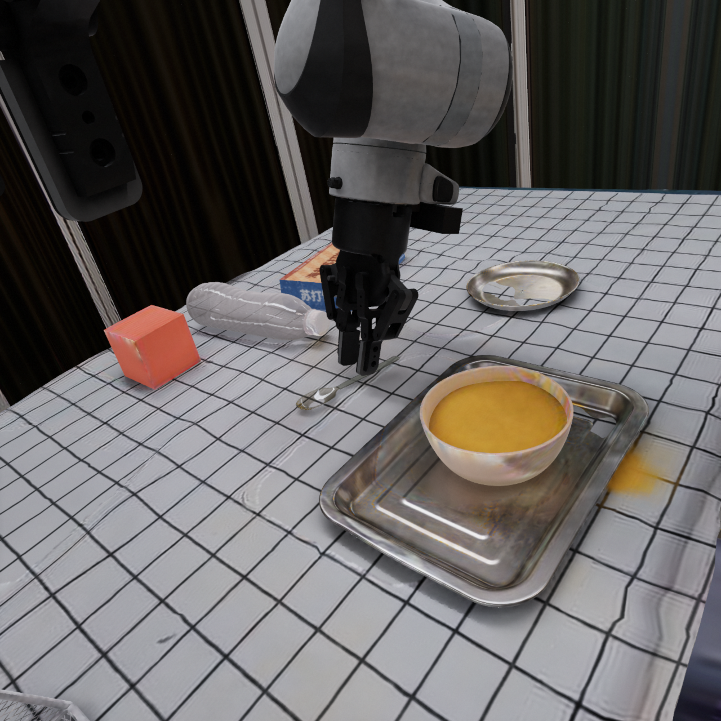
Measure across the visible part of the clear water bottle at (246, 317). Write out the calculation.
Real size ~ 5.6 cm
Opposite edges: (244, 333), (251, 291)
Size in pixels = sqrt((251 - 244)**2 + (333 - 291)**2) = 43 px
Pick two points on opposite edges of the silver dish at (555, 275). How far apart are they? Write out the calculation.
Real size ~ 13.8 cm
Opposite edges: (466, 289), (579, 282)
Size in pixels = sqrt((579 - 466)**2 + (289 - 282)**2) = 113 px
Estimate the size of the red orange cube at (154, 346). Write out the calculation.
Real size ~ 10.0 cm
Opposite edges: (119, 364), (189, 329)
Size in pixels = sqrt((189 - 119)**2 + (364 - 329)**2) = 78 px
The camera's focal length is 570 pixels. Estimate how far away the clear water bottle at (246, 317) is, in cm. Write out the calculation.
Distance = focal length * real size / size in pixels = 570 * 5.6 / 43 = 74.2 cm
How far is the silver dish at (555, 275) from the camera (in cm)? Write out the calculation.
Distance = focal length * real size / size in pixels = 570 * 13.8 / 113 = 69.6 cm
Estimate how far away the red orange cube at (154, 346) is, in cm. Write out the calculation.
Distance = focal length * real size / size in pixels = 570 * 10.0 / 78 = 73.1 cm
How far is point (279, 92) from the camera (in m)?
0.404
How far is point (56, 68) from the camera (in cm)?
12.5
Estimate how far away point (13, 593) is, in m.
0.442
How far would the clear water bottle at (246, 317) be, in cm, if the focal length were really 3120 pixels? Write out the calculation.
Distance = focal length * real size / size in pixels = 3120 * 5.6 / 43 = 406.3 cm
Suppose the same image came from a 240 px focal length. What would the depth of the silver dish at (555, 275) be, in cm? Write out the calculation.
Distance = focal length * real size / size in pixels = 240 * 13.8 / 113 = 29.3 cm
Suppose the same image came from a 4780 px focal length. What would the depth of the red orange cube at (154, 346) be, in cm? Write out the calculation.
Distance = focal length * real size / size in pixels = 4780 * 10.0 / 78 = 612.8 cm
